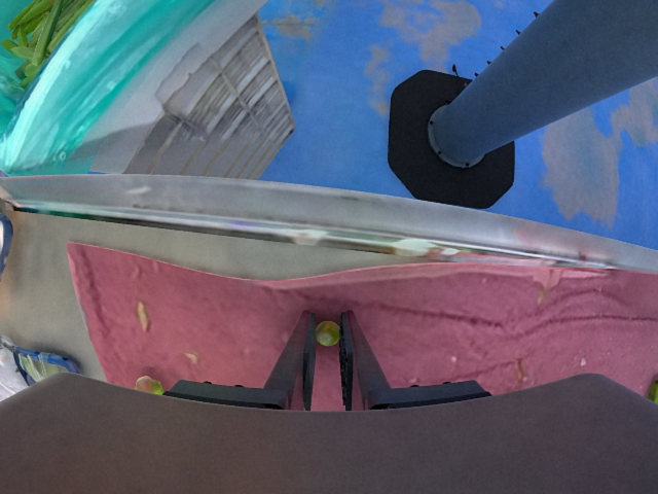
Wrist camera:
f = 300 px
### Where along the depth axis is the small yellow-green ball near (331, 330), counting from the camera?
roughly 139 millimetres

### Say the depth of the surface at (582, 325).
roughly 147 millimetres

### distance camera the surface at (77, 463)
roughly 22 millimetres

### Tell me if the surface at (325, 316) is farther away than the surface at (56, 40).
no

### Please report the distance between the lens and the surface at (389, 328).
roughly 146 millimetres

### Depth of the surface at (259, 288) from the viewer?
roughly 146 millimetres

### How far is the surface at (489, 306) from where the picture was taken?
roughly 146 millimetres

